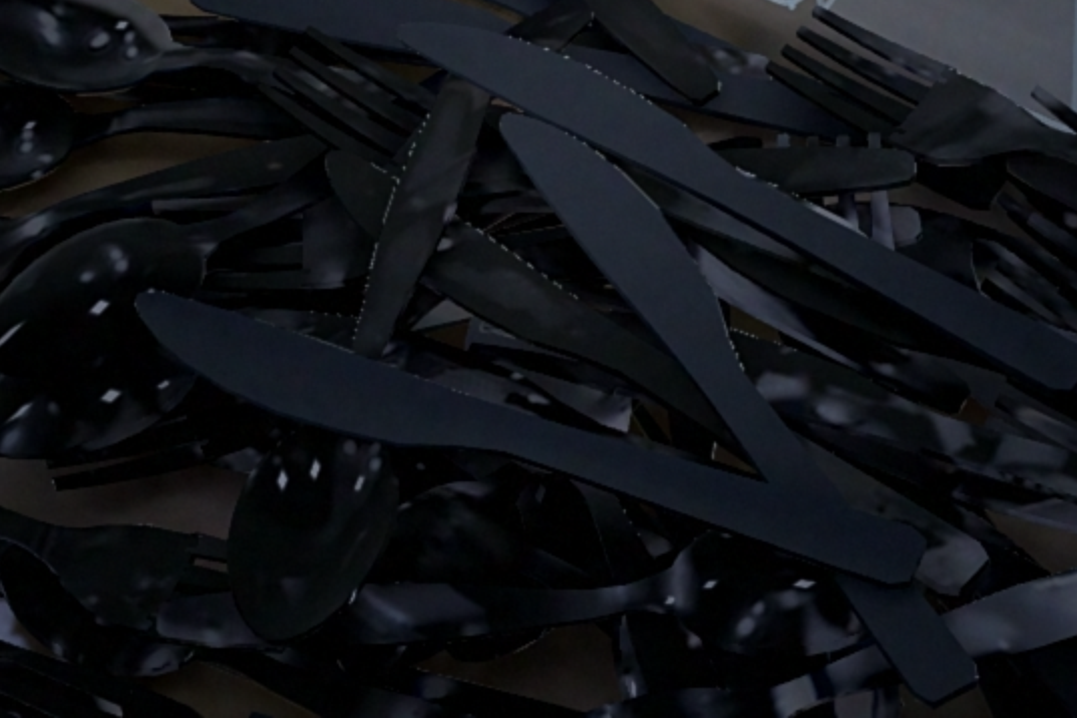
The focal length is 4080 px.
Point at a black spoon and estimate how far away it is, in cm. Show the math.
Position in the image: (299, 510)
Endpoints: (232, 512), (379, 561)
Apparent size = √((379 - 232)² + (561 - 512)²) = 155 px
Actual size ≈ 3.2 cm
Distance from the camera = focal length × actual size / apparent size = 4080 × 3.2 / 155 = 84.2 cm
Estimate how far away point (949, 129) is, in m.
0.882
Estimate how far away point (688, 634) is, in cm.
79.7
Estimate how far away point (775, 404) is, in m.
0.820
